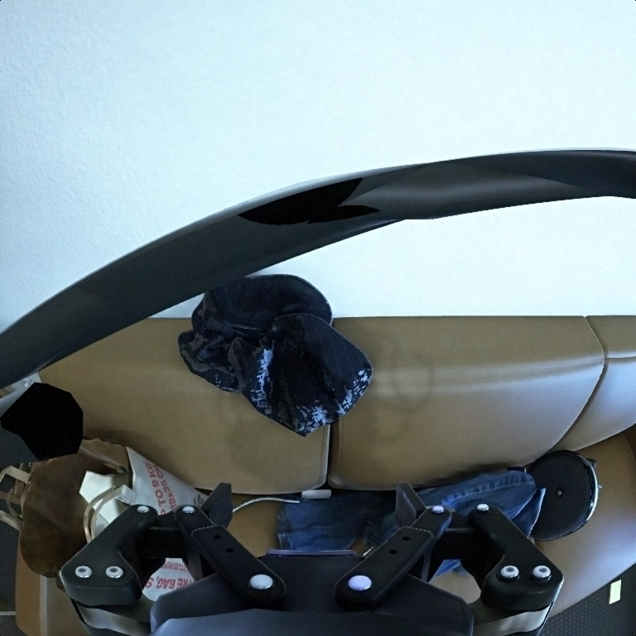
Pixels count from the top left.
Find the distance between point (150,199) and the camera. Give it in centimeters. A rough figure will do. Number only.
33
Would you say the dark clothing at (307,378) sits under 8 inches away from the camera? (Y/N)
N.
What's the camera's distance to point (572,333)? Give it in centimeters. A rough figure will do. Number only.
49
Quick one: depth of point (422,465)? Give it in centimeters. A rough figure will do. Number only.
51
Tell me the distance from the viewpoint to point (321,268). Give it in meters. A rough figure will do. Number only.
0.43
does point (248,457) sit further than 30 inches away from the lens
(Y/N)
N.
